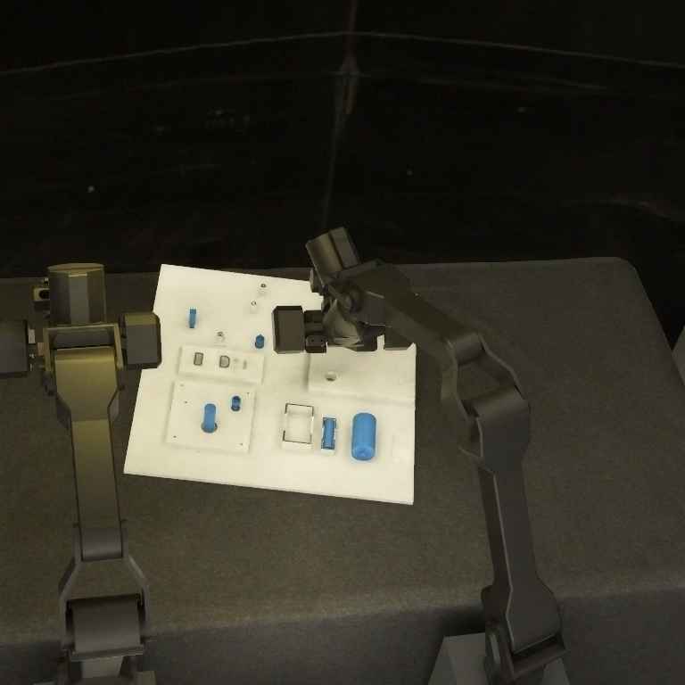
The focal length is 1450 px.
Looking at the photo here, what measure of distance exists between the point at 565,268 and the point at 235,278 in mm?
521

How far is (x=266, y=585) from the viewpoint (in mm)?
1821

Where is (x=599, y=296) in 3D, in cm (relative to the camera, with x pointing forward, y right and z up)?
(223.7, 39.7, 7.1)

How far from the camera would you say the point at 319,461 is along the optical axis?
195.1cm

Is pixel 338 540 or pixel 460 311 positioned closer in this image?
pixel 338 540

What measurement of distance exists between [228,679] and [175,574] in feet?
0.545

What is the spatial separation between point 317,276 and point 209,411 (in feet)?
0.756

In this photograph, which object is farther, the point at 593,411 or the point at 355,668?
the point at 593,411

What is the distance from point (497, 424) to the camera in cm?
159.2

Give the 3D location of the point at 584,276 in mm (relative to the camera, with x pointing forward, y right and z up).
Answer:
(2261, 377, 104)

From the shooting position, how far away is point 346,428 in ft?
6.543

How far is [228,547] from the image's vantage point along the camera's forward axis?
1851mm

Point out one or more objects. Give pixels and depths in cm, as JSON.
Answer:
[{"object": "large blue cylinder", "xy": [364, 446], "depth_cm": 193.7}]

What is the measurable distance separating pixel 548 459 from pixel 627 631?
25.4 centimetres

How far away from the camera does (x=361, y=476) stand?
1943mm

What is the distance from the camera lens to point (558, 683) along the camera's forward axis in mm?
1780

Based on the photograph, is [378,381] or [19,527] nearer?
[19,527]

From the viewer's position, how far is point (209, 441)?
6.366ft
